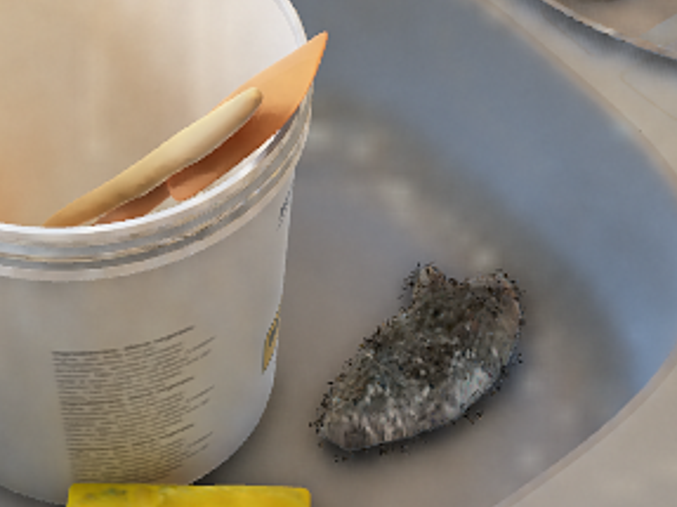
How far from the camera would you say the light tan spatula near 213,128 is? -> 28.2 inches
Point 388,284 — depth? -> 37.2 inches
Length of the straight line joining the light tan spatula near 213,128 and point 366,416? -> 8.0 inches
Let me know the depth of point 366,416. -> 34.3 inches
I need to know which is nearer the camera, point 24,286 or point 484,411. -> Point 24,286
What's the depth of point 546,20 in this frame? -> 35.2 inches
